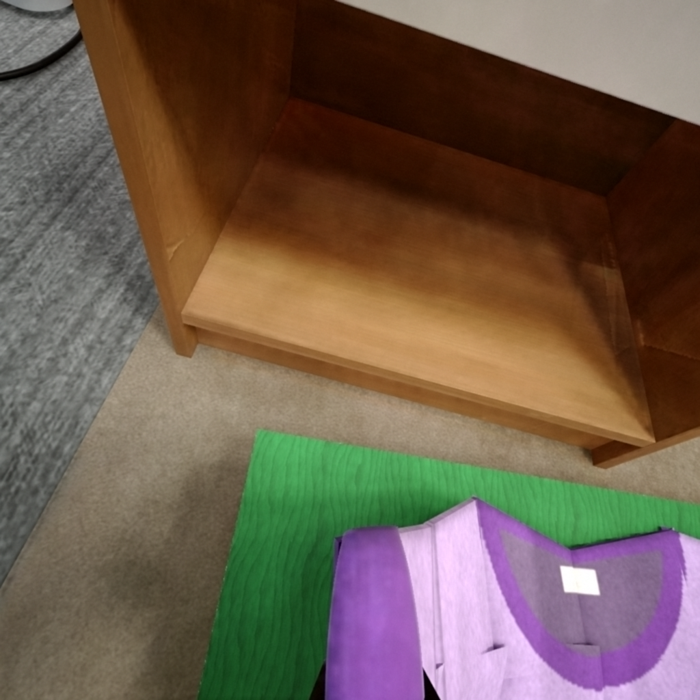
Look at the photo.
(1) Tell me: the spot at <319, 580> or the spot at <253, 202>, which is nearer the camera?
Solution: spot at <319, 580>
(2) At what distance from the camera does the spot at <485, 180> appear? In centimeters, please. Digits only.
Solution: 45.8
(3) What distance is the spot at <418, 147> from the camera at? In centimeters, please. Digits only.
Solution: 46.2
